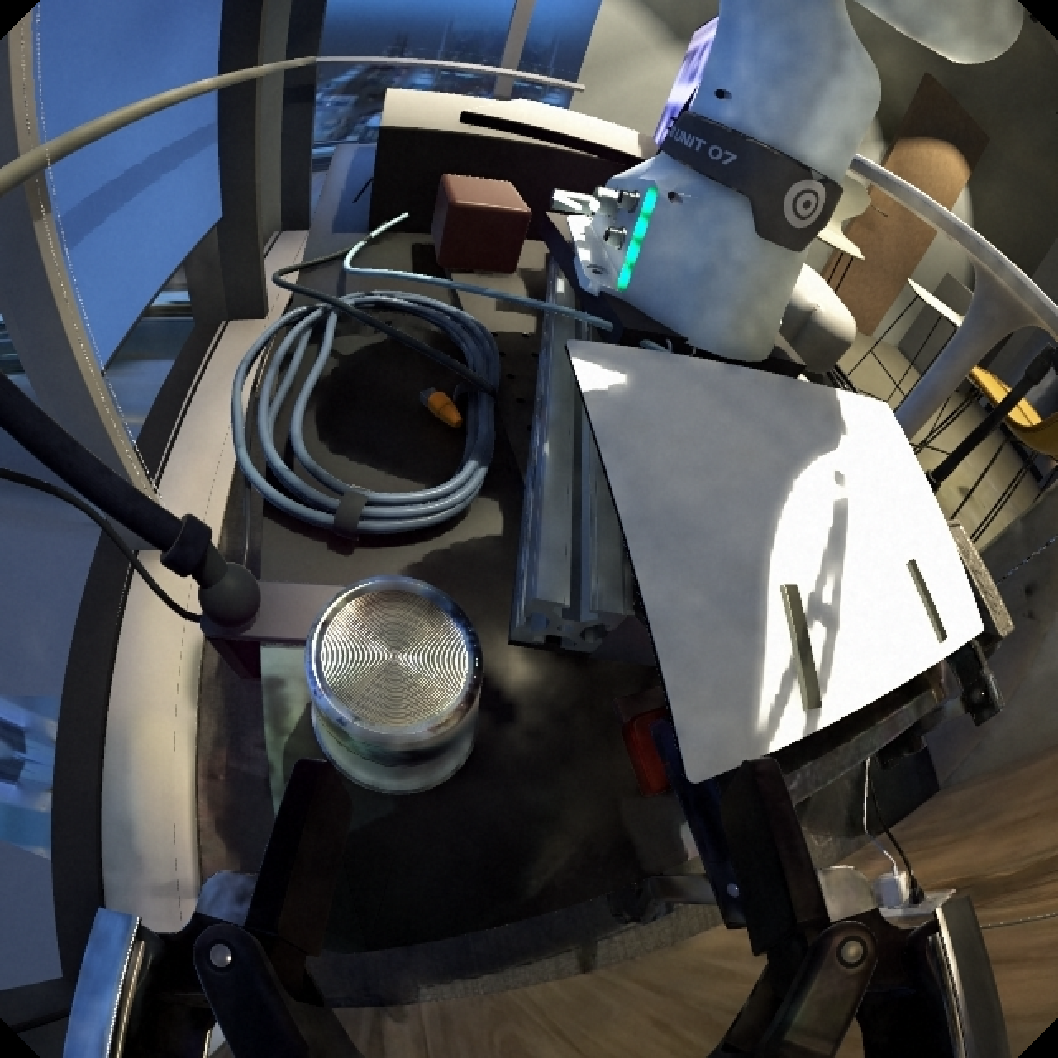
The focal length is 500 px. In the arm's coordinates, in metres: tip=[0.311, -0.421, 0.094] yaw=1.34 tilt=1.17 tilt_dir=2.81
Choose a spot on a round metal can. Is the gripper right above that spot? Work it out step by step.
Round metal can: pixel (420, 657)
Where the gripper would land: (471, 790)
Error right in the picture ≈ -0.025 m
Error up in the picture ≈ 0.031 m
Picture right, in the arm's axes = (cos(yaw), sin(yaw)) = (cos(1.34), sin(1.34)) = (0.229, 0.973)
Picture up, in the arm's axes = (-sin(yaw), cos(yaw)) = (-0.973, 0.229)
Move = error right × picture right + error up × picture up = -0.025 × (0.229, 0.973) + 0.031 × (-0.973, 0.229) = (-0.036, -0.017) m
New position = tip + move = (0.311, -0.421) + (-0.036, -0.017) = (0.275, -0.438) m
Length of the move = √((-0.036)² + (-0.017)²) = 0.040 m
Lined up (within 0.02 m)? 0.040 ≥ 0.02, so no
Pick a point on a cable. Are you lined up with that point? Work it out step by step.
Cable: pixel (572, 314)
Where the gripper would land: (471, 790)
Error right in the picture ≈ 0.039 m
Error up in the picture ≈ 0.265 m
Picture right, in the arm's axes = (cos(yaw), sin(yaw)) = (cos(1.34), sin(1.34)) = (0.229, 0.973)
Picture up, in the arm's axes = (-sin(yaw), cos(yaw)) = (-0.973, 0.229)
Move = error right × picture right + error up × picture up = 0.039 × (0.229, 0.973) + 0.265 × (-0.973, 0.229) = (-0.249, 0.099) m
New position = tip + move = (0.311, -0.421) + (-0.249, 0.099) = (0.062, -0.322) m
Length of the move = √((-0.249)² + 0.099²) = 0.268 m
Lined up (within 0.02 m)? 0.268 ≥ 0.02, so no
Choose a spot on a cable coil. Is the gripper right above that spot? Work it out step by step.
Cable coil: pixel (417, 511)
Where the gripper would land: (471, 790)
Error right in the picture ≈ -0.034 m
Error up in the picture ≈ 0.122 m
Picture right, in the arm's axes = (cos(yaw), sin(yaw)) = (cos(1.34), sin(1.34)) = (0.229, 0.973)
Picture up, in the arm's axes = (-sin(yaw), cos(yaw)) = (-0.973, 0.229)
Move = error right × picture right + error up × picture up = -0.034 × (0.229, 0.973) + 0.122 × (-0.973, 0.229) = (-0.126, -0.005) m
New position = tip + move = (0.311, -0.421) + (-0.126, -0.005) = (0.185, -0.426) m
Length of the move = √((-0.126)² + (-0.005)²) = 0.126 m
Lined up (within 0.02 m)? 0.126 ≥ 0.02, so no
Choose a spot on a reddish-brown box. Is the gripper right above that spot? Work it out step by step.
Reddish-brown box: pixel (491, 225)
Where the gripper would land: (471, 790)
Error right in the picture ≈ -0.022 m (as if seen from straight overhead; perspective puts the point's pixel right of the landing spot)
Error up in the picture ≈ 0.403 m
Picture right, in the arm's axes = (cos(yaw), sin(yaw)) = (cos(1.34), sin(1.34)) = (0.229, 0.973)
Picture up, in the arm's axes = (-sin(yaw), cos(yaw)) = (-0.973, 0.229)
Move = error right × picture right + error up × picture up = -0.022 × (0.229, 0.973) + 0.403 × (-0.973, 0.229) = (-0.397, 0.071) m
New position = tip + move = (0.311, -0.421) + (-0.397, 0.071) = (-0.086, -0.350) m
Length of the move = √((-0.397)² + 0.071²) = 0.403 m
Lined up (within 0.02 m)? 0.403 ≥ 0.02, so no
